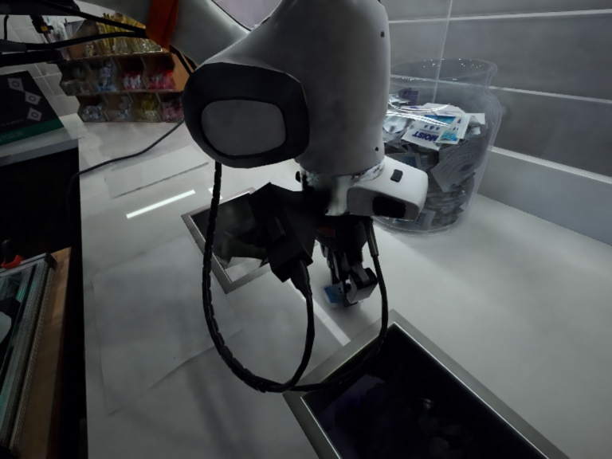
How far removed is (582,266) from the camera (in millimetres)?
417

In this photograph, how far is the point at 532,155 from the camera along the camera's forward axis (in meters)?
0.490

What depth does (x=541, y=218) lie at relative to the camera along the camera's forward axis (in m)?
0.509

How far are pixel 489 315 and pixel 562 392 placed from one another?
0.327 feet

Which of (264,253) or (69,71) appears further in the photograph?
(69,71)

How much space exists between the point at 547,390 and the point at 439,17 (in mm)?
617

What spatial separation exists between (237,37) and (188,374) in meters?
0.400

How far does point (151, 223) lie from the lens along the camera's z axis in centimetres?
62.6

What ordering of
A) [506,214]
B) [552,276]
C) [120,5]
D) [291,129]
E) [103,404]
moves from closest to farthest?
[291,129] < [120,5] < [103,404] < [552,276] < [506,214]

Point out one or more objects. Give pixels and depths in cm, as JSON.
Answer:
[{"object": "white rectangular sheet", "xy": [160, 292], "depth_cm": 45.6}, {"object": "white sachet", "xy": [331, 297], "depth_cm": 41.1}, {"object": "power cord", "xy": [81, 172], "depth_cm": 87.6}]

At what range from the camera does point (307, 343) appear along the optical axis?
0.691ft

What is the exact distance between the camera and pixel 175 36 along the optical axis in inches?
11.21

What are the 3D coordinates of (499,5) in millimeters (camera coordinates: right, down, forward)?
(311, -361, 439)

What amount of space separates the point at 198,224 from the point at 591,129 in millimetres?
747

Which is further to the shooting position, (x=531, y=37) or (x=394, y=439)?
(x=394, y=439)

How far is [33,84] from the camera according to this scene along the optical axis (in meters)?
1.251

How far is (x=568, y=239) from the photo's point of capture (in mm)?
462

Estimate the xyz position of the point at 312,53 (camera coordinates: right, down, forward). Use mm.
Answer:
(5, -124, 192)
